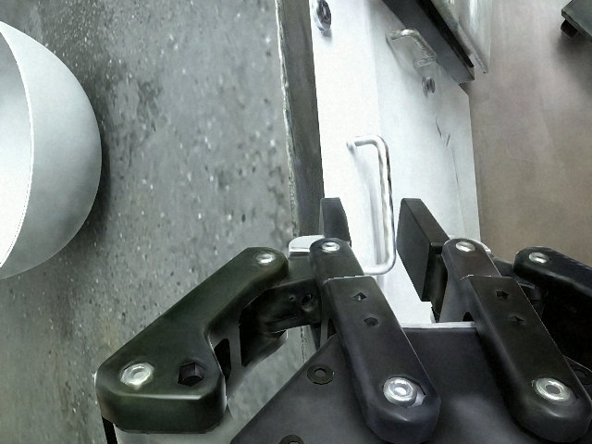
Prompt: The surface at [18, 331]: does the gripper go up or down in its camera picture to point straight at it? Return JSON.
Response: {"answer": "down"}

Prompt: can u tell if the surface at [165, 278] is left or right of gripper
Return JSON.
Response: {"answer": "left"}

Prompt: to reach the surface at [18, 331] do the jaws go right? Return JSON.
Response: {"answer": false}

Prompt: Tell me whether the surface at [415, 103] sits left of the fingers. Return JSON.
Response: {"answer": false}

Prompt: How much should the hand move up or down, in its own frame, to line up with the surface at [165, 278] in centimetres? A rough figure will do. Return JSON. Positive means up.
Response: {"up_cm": -8}

